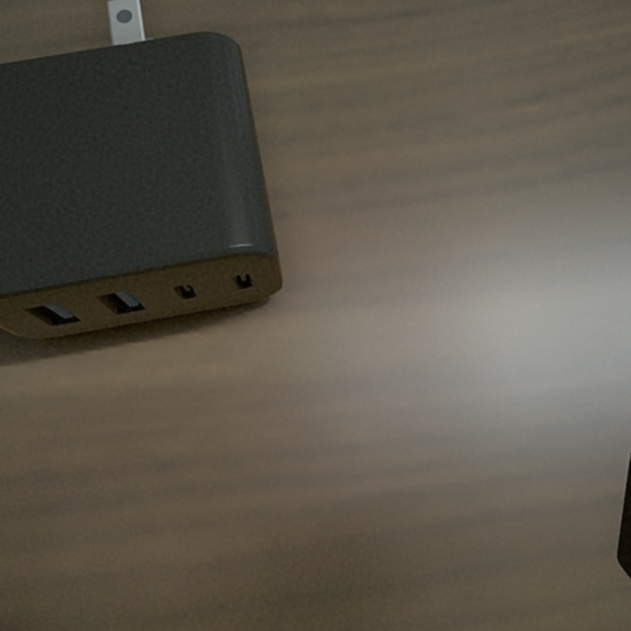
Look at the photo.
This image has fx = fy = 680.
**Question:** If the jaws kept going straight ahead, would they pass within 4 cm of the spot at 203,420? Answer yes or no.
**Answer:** Yes.

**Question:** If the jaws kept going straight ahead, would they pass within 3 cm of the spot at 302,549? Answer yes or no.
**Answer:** No.

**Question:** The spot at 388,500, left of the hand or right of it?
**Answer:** right

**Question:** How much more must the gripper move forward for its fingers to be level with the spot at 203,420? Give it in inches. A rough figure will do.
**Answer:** 2

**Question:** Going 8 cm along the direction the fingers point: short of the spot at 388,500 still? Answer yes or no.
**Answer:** No.

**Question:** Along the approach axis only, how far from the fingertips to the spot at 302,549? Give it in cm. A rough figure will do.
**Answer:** 5

